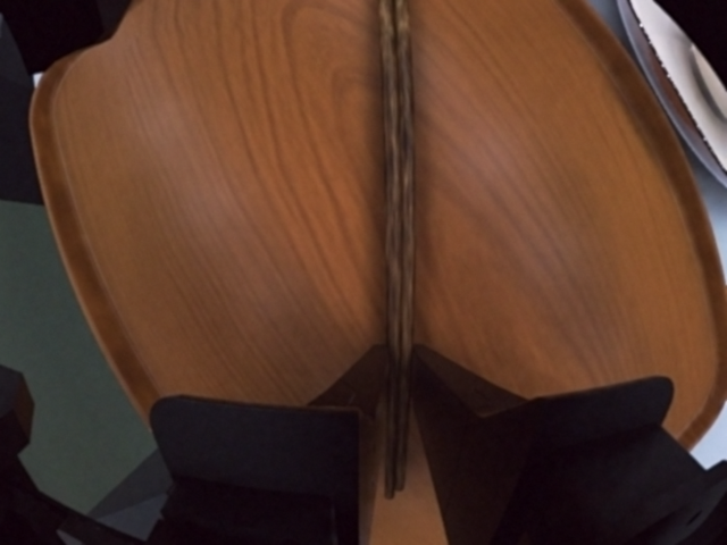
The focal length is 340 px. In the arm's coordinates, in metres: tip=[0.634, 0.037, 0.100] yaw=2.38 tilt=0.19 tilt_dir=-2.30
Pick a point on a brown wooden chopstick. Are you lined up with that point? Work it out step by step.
Brown wooden chopstick: pixel (387, 103)
Spot straight below the gripper: (393, 354)
Error right in the picture ≈ -0.002 m
Error up in the picture ≈ 0.084 m
Picture right, in the arm's axes = (cos(yaw), sin(yaw)) = (cos(2.38), sin(2.38)) = (-0.724, 0.690)
Picture up, in the arm's axes = (-sin(yaw), cos(yaw)) = (-0.690, -0.724)
Move = error right × picture right + error up × picture up = -0.002 × (-0.724, 0.690) + 0.084 × (-0.690, -0.724) = (-0.057, -0.062) m
New position = tip + move = (0.634, 0.037) + (-0.057, -0.062) = (0.577, -0.025) m
Distance to move = √((-0.057)² + (-0.062)²) = 0.084 m
Lined up (within 0.02 m)? 0.084 ≥ 0.02, so no
